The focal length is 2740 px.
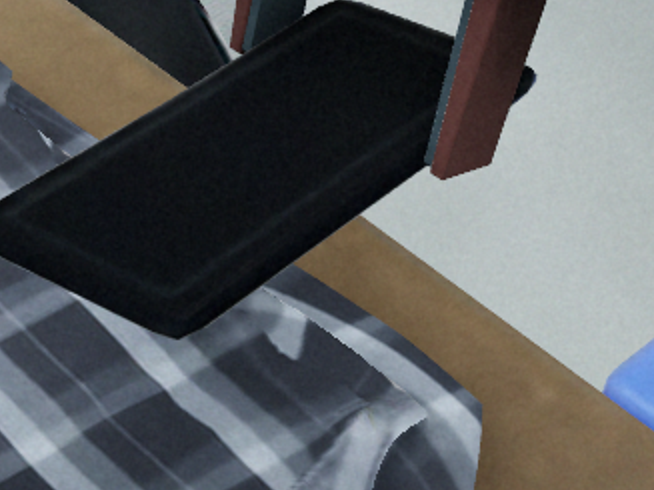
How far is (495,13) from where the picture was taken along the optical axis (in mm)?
688

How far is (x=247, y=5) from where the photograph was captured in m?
0.748

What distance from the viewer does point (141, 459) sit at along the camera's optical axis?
0.823 metres

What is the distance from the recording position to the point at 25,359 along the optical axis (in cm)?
85.3

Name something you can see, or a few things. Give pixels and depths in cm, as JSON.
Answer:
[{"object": "black phone", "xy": [255, 189], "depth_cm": 70.4}]

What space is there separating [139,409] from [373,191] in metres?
0.163

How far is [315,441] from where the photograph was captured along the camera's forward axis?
0.828m

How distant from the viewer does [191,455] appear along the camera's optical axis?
2.702 ft

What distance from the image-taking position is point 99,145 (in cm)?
71.8

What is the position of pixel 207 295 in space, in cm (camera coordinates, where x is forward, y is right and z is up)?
(67.4, -2.9, -1.2)

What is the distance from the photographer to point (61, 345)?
0.858m

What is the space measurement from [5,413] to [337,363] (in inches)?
4.09

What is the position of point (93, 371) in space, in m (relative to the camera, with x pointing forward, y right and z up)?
(0.850, -0.073, -0.039)
